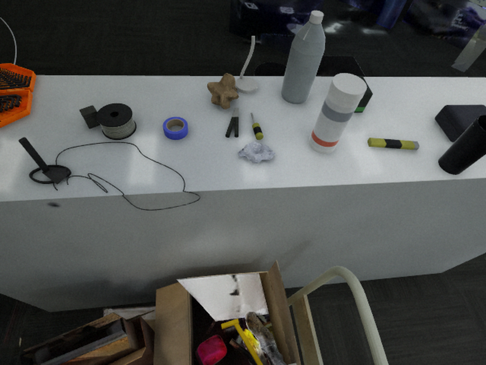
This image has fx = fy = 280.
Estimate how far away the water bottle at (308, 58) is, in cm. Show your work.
Actual size: about 8.9 cm
Opposite edges: (290, 52), (320, 62)
Apparent size = sqrt((320 - 290)^2 + (62 - 52)^2) = 32 px
Distance = focal length * actual size / apparent size = 280 * 8.9 / 32 = 77.9 cm
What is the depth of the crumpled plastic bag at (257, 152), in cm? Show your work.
Actual size: about 7.3 cm
Opposite edges: (245, 146), (270, 159)
Apparent size = sqrt((270 - 245)^2 + (159 - 146)^2) = 28 px
Distance = focal length * actual size / apparent size = 280 * 7.3 / 28 = 73.0 cm
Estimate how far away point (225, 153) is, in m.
0.738
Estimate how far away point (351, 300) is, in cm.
158.6
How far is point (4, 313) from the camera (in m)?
1.407
